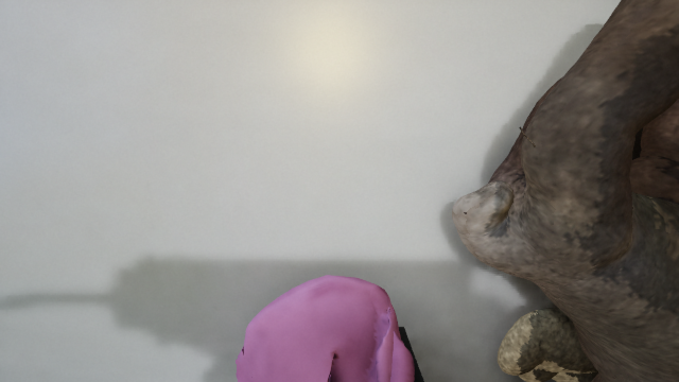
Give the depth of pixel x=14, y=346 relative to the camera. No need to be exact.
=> Approx. 0.15 m.
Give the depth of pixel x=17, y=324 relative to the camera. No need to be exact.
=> Approx. 0.15 m.
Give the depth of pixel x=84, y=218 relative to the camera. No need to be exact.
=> Approx. 0.14 m.
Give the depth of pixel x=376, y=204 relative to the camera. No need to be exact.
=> Approx. 0.14 m.
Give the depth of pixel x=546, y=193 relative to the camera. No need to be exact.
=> Approx. 0.10 m.
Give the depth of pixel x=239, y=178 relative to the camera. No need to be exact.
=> Approx. 0.14 m.
